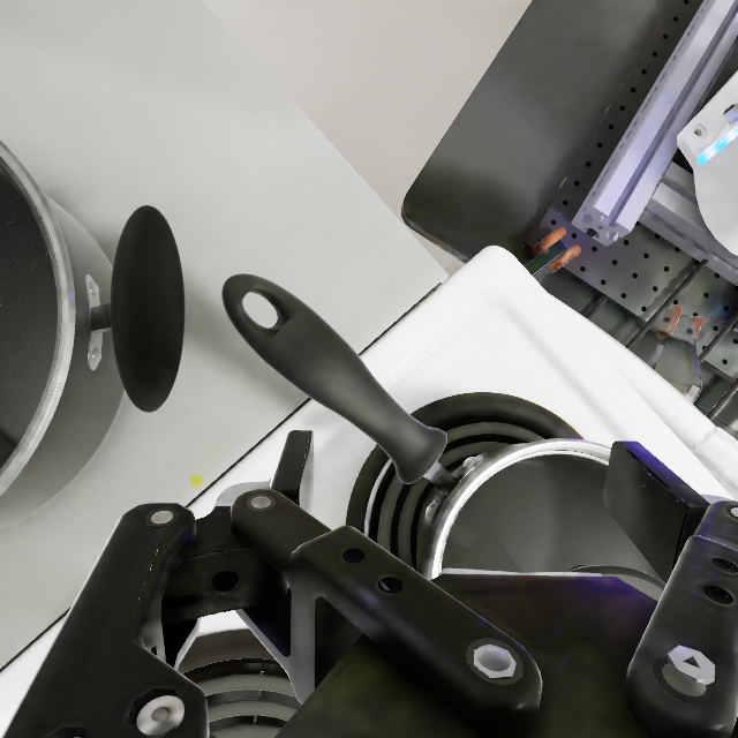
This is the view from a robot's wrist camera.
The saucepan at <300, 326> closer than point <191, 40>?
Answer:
yes
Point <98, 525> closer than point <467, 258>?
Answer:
yes
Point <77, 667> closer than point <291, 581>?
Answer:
yes
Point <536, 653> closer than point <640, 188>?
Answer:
yes
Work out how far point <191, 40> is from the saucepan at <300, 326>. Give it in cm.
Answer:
25.8
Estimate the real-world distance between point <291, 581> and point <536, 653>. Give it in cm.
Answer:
4.1
